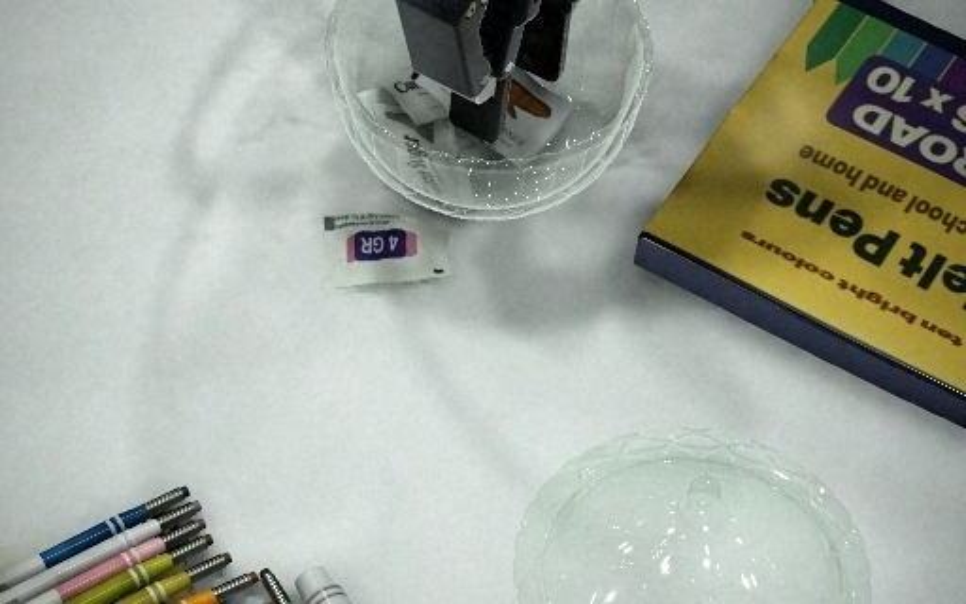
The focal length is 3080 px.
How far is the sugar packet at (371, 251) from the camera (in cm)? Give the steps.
Actual size ≈ 4.6 cm
Edge pixels: (324, 251), (447, 251)
Size in pixels = 447 - 324 = 123 px
Depth = focal length * actual size / size in pixels = 3080 * 4.6 / 123 = 115.2 cm
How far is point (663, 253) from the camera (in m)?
1.143
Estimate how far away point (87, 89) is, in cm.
120.6
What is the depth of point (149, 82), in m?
1.210
